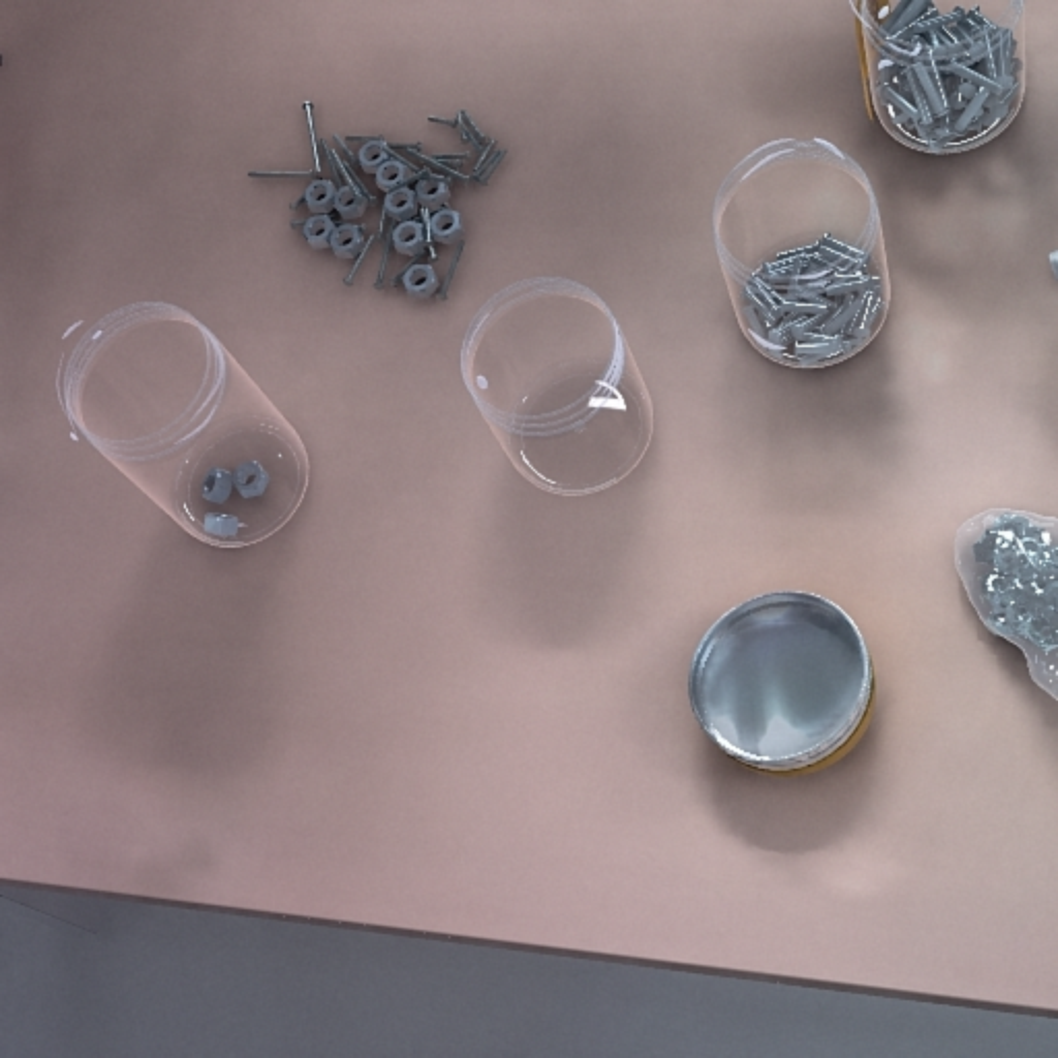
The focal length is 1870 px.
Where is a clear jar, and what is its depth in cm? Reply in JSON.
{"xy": [137, 418], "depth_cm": 100.7}
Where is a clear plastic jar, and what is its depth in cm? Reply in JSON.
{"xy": [534, 372], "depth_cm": 101.7}
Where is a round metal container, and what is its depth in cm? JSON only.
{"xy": [744, 685], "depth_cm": 90.0}
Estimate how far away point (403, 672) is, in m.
0.979
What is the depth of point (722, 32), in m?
1.083
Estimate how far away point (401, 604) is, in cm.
99.5
